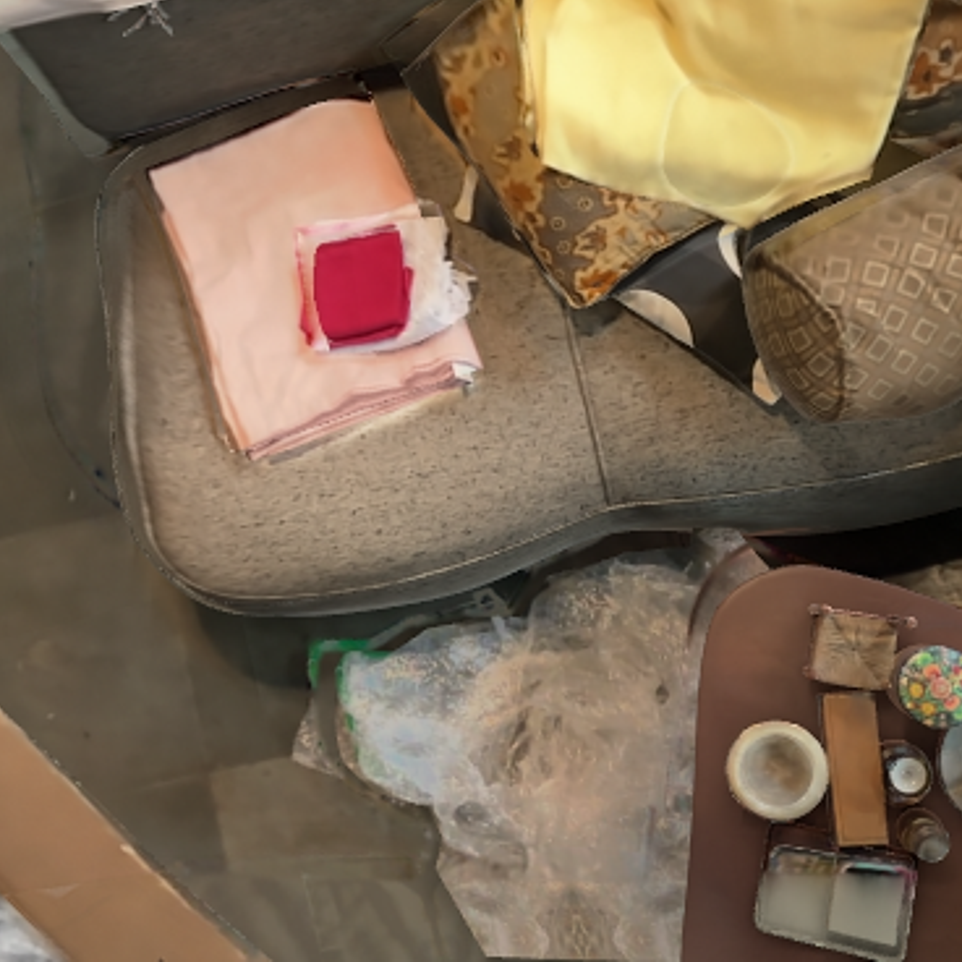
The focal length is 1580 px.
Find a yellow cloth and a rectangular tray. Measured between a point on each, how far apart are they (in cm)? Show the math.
Yellow cloth: at (764, 16), depth ≈ 169.4 cm
Rectangular tray: at (869, 903), depth ≈ 184.1 cm
Gap across the image ≈ 100.7 cm
Depth gap = 184.1 - 169.4 = 14.7 cm
Straight-line distance = √(gap across the image² + depth gap²) = √(100.7² + 14.7²) = 101.8 cm
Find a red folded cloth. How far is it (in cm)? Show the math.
Position in the image: (375, 273)
Opposite edges: (353, 238), (367, 339)
Apparent size = √((367 - 353)² + (339 - 238)²) = 102 px
Actual size ≈ 12.8 cm
Distance = focal length × actual size / apparent size = 1580 × 12.8 / 102 = 198.3 cm
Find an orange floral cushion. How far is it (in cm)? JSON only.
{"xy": [495, 79], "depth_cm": 179.7}
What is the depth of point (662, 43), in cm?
173.9
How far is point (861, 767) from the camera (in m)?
1.84
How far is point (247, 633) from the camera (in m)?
2.46
